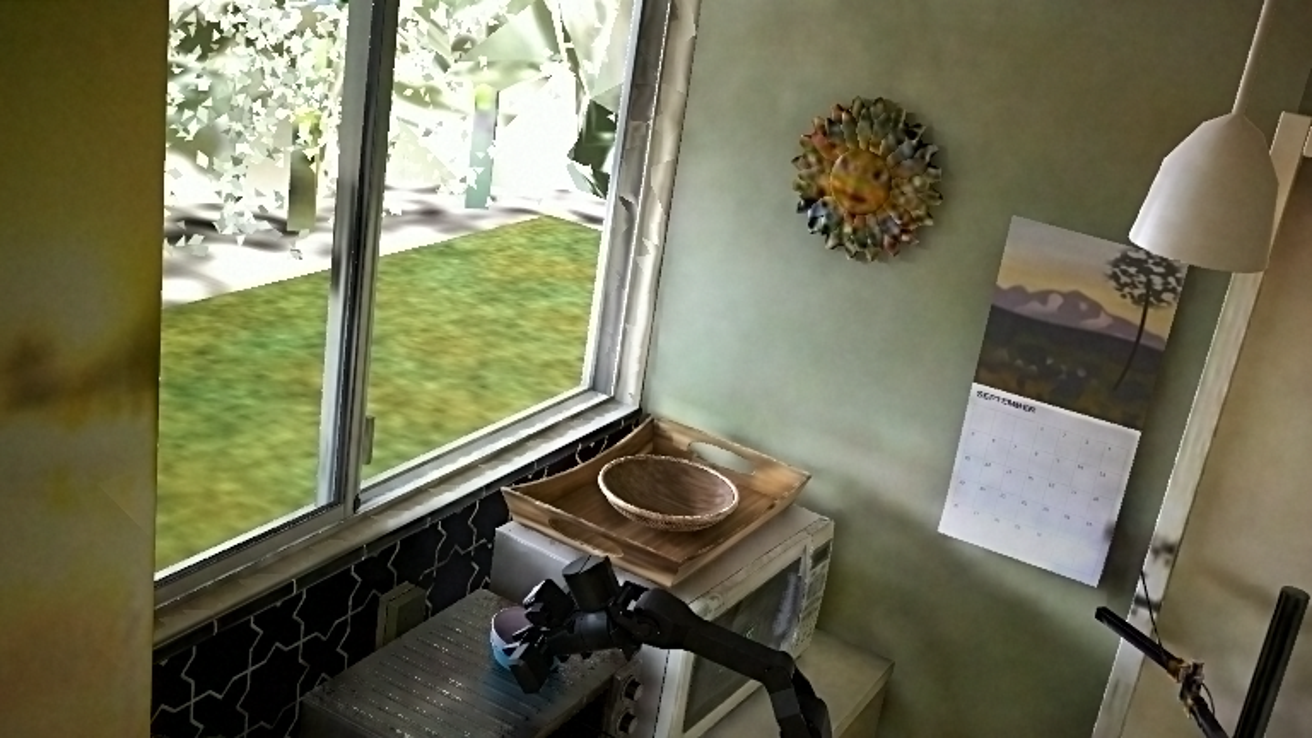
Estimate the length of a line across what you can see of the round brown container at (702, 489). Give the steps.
Actual size ≈ 24.7 cm
Edge pixels: (598, 479), (736, 507)
Size in pixels = √((736 − 598)² + (507 − 479)²) = 141 px
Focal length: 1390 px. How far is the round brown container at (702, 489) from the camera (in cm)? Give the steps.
Distance from the camera = focal length × actual size / size in pixels = 1390 × 24.7 / 141 = 243.5 cm
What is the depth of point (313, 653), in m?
2.15
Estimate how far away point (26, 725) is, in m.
1.19
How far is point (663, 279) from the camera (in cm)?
280.7
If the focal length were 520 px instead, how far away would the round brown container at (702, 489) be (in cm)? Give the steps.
Distance from the camera = focal length × actual size / size in pixels = 520 × 24.7 / 141 = 91.1 cm
